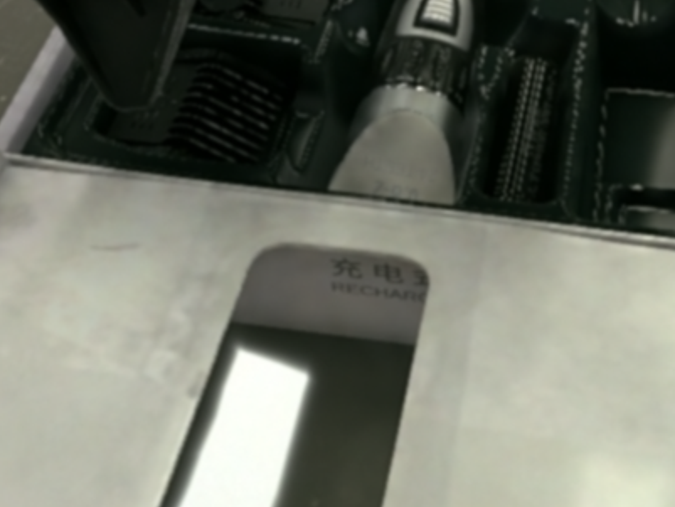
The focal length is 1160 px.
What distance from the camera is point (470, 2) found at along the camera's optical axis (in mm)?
388

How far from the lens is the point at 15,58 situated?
0.448 meters

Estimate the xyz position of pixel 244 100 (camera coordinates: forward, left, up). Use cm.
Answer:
(36.3, 2.7, 4.6)

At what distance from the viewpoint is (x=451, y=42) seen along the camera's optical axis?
0.372m

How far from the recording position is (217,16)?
382 mm

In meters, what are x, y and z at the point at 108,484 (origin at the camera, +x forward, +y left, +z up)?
(0.256, 0.047, -0.049)

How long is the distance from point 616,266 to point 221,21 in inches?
6.08

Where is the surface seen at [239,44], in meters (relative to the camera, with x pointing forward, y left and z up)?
(0.368, 0.029, 0.064)

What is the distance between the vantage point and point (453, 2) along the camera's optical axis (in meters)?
0.382

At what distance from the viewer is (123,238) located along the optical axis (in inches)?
11.89

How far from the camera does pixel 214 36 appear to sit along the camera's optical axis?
0.368m

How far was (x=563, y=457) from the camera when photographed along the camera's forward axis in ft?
0.820

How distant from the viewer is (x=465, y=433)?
256 mm
